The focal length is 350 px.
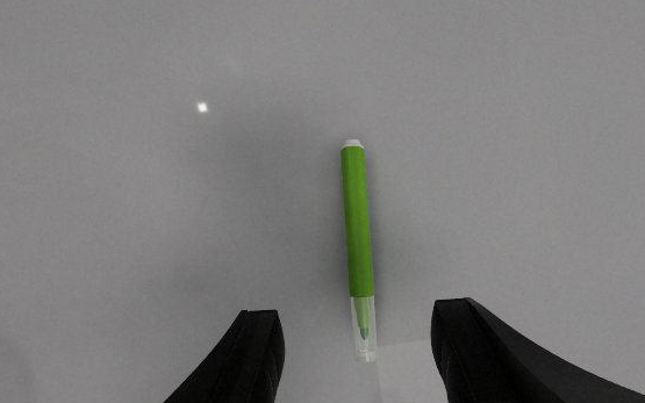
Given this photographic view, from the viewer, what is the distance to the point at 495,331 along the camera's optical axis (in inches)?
3.21

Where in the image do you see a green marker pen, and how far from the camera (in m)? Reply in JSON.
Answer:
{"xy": [364, 276], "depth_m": 0.194}

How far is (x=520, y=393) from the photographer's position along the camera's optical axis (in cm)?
6.8

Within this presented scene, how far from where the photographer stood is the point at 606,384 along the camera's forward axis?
0.182 feet

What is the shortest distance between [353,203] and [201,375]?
0.434 ft

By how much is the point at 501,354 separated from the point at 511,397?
0.010 meters

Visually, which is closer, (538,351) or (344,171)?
(538,351)

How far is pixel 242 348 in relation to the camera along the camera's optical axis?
0.318 feet

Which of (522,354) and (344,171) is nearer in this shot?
(522,354)

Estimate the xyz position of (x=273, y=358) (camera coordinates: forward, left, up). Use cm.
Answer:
(9.9, 1.3, -4.5)

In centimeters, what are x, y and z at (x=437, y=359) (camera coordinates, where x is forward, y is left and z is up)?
(9.8, -3.5, -4.7)

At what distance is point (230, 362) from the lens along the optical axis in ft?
0.302

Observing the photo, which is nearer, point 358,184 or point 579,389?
point 579,389

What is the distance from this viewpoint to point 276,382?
0.323 feet

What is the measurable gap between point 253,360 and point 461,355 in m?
0.054

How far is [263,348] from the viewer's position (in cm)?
9.6

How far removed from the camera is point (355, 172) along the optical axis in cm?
20.6
